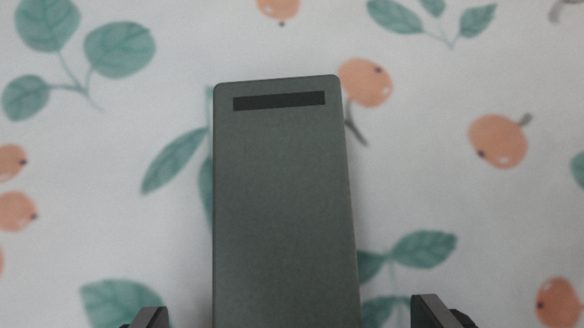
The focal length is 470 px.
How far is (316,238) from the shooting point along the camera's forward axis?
15.0 centimetres

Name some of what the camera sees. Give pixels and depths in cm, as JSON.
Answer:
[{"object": "grey eraser", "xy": [285, 245], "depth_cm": 15.0}]

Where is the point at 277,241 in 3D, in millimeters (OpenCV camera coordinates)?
(-4, 25, 150)

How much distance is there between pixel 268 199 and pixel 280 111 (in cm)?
3.1

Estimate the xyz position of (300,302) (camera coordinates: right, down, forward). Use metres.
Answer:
(0.003, 0.042, 0.144)

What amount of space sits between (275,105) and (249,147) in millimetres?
18

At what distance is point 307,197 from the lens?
0.15 meters

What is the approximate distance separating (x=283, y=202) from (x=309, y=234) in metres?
0.01

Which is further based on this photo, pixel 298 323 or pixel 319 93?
pixel 319 93

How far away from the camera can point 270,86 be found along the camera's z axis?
0.548 ft

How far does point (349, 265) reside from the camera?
0.481 ft

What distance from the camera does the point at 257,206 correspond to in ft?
0.51

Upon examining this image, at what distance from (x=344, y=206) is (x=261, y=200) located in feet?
0.09

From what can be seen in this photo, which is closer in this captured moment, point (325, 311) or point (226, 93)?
point (325, 311)

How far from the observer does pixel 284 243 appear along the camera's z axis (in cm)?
15.0

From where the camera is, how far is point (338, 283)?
145mm

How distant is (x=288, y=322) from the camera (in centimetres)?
14.3
